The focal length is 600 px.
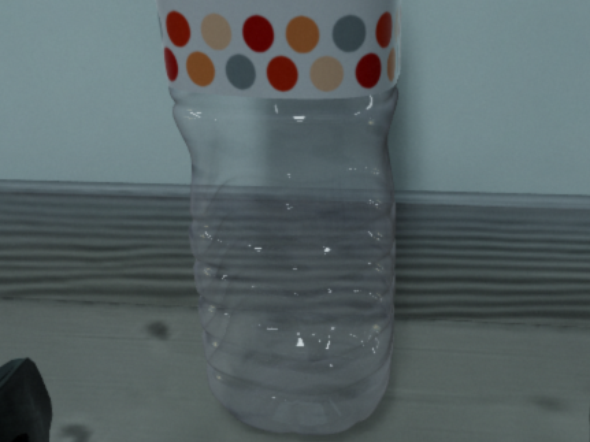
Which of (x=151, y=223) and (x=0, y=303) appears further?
(x=0, y=303)

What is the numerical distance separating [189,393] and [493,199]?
0.136 meters

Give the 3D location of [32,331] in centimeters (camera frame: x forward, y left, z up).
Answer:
(26.0, 10.9, -4.6)

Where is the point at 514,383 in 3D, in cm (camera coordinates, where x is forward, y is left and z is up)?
(20.8, -7.8, -5.8)

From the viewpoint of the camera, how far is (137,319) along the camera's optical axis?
0.264m

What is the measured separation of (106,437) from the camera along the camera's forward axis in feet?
0.646

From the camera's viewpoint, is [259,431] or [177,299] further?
[177,299]

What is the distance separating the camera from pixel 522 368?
0.708 ft

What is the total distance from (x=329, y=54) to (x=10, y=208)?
18.8 cm

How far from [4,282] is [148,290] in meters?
0.069

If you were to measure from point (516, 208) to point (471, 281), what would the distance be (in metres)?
0.035

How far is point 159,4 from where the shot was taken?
0.146 m

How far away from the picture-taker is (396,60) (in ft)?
0.505

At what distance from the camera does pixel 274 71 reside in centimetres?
14.0

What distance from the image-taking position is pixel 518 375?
0.696 feet

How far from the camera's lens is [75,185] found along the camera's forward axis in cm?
27.1

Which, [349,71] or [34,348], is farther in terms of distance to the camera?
[34,348]
